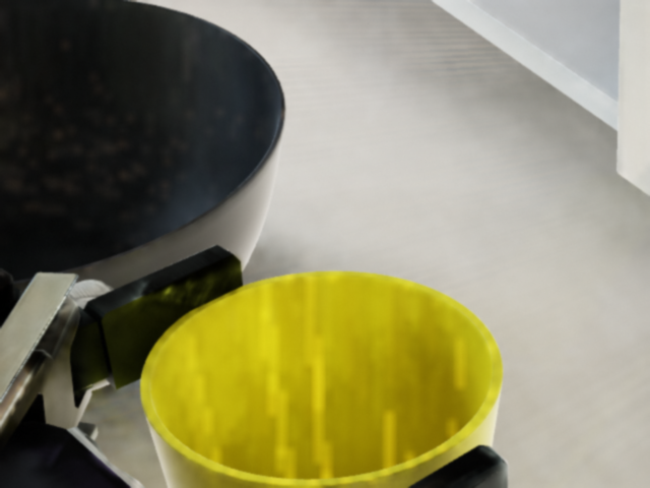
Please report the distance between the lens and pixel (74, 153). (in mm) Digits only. 665
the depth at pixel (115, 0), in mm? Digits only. 651
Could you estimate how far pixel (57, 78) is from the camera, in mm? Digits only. 664
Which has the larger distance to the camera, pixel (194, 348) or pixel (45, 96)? pixel (45, 96)
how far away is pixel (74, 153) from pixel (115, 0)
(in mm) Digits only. 51
